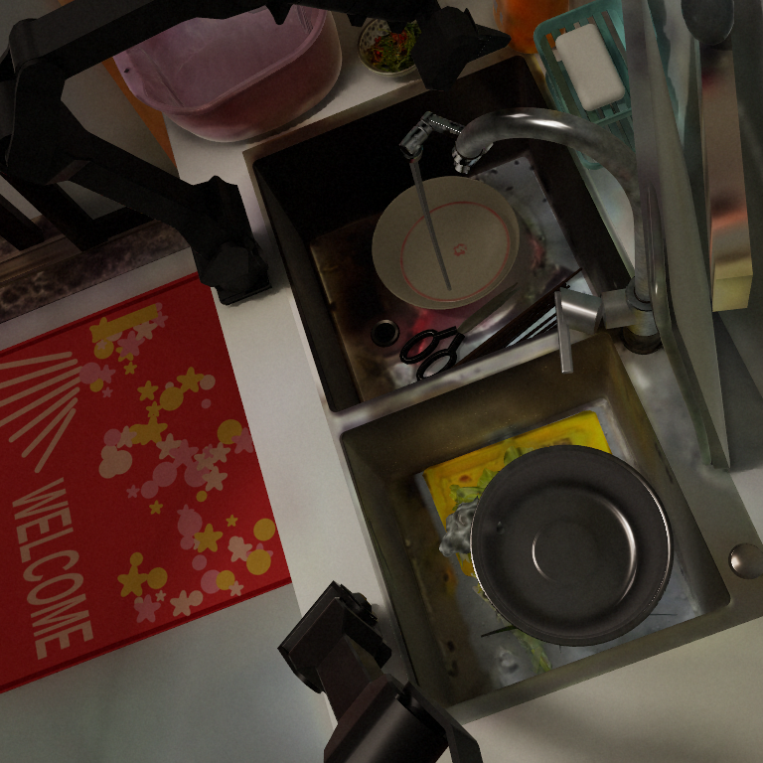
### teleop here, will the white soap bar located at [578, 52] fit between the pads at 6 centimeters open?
yes

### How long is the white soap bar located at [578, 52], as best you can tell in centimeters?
8.2 centimeters

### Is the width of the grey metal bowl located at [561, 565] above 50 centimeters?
no

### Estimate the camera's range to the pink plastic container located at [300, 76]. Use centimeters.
116.9 centimeters

